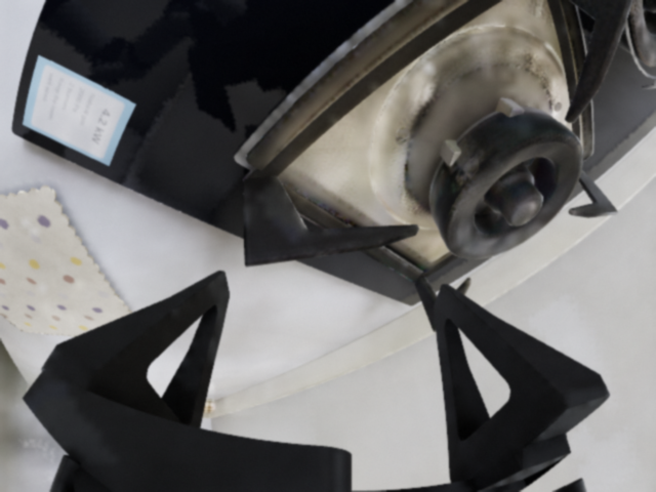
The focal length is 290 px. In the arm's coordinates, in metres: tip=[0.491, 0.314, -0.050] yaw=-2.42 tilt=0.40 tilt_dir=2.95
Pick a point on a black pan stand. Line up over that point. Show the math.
Black pan stand: at (278, 205)
Where the gripper would land: (324, 253)
Offset right in the picture ≈ -0.018 m
Offset up in the picture ≈ 0.002 m
Picture right, in the arm's axes = (cos(yaw), sin(yaw)) = (cos(-2.42), sin(-2.42)) = (-0.751, -0.661)
Picture up, in the arm's axes = (-sin(yaw), cos(yaw)) = (0.661, -0.751)
Move = offset right × picture right + offset up × picture up = -0.018 × (-0.751, -0.661) + 0.002 × (0.661, -0.751) = (0.015, 0.010) m
Goal = tip + move = (0.491, 0.314) + (0.015, 0.010) = (0.506, 0.324) m
Distance to move = √(0.015² + 0.010²) = 0.018 m
Lined up before moving (within 0.02 m)? 0.018 < 0.02, so yes
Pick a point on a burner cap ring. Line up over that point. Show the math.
Burner cap ring: at (525, 206)
Where the gripper would land: (324, 253)
Offset right in the picture ≈ 0.136 m
Offset up in the picture ≈ -0.001 m
Picture right, in the arm's axes = (cos(yaw), sin(yaw)) = (cos(-2.42), sin(-2.42)) = (-0.751, -0.661)
Picture up, in the arm's axes = (-sin(yaw), cos(yaw)) = (0.661, -0.751)
Move = offset right × picture right + offset up × picture up = 0.136 × (-0.751, -0.661) + (-0.001) × (0.661, -0.751) = (-0.103, -0.089) m
Goal = tip + move = (0.491, 0.314) + (-0.103, -0.089) = (0.388, 0.225) m
Distance to move = √((-0.103)² + (-0.089)²) = 0.136 m
Lined up before moving (within 0.02 m)? 0.136 ≥ 0.02, so no
